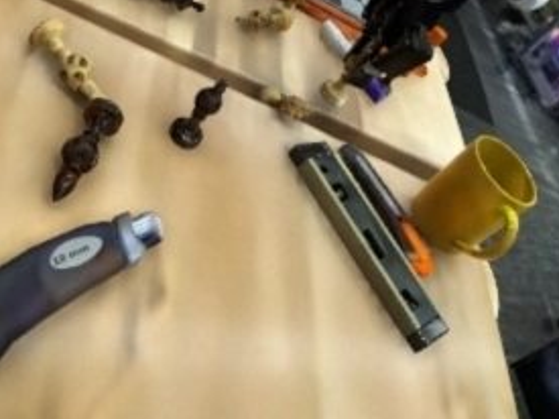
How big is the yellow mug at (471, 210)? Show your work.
Actual span ~ 12.8 cm
Edge pixels: (435, 247), (522, 160)
Apparent span = sqrt((522 - 435)**2 + (247 - 160)**2) = 123 px
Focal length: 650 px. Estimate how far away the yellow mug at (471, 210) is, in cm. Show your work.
Depth = focal length * actual span / apparent span = 650 * 12.8 / 123 = 67.6 cm
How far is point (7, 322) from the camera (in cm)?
31.0
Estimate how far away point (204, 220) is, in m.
0.482
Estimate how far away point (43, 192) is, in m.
0.407
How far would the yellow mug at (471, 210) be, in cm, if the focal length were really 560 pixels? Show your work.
Depth = focal length * actual span / apparent span = 560 * 12.8 / 123 = 58.3 cm
